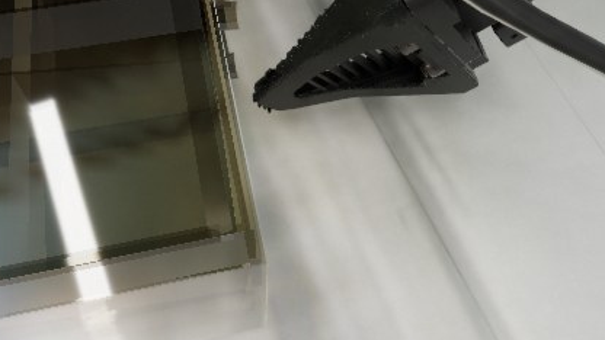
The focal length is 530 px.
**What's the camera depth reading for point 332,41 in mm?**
~164 mm

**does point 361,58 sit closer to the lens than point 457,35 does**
nope

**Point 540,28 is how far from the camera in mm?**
~103 mm

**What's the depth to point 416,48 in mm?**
~163 mm

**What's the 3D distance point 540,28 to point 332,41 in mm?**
~72 mm

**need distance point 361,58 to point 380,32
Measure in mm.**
~38 mm

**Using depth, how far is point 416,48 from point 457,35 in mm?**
~12 mm

